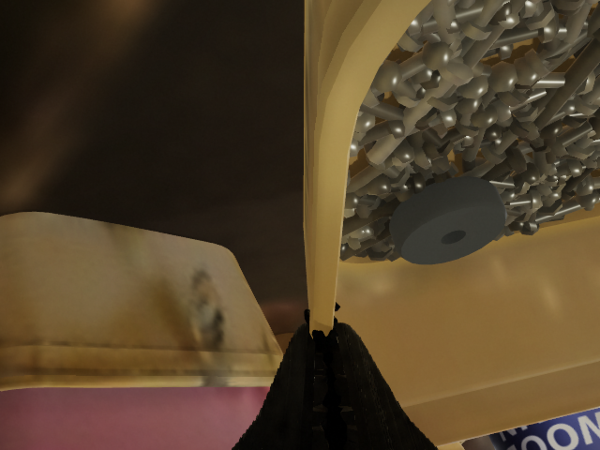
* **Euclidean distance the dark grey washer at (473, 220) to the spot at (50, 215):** 159 millimetres
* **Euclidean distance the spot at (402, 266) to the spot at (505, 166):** 50 millimetres
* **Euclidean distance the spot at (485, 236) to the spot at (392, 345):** 43 millimetres
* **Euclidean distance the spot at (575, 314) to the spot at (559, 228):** 28 millimetres
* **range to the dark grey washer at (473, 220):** 187 millimetres
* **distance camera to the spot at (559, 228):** 228 millimetres
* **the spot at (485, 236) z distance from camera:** 197 millimetres
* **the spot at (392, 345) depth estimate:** 212 millimetres
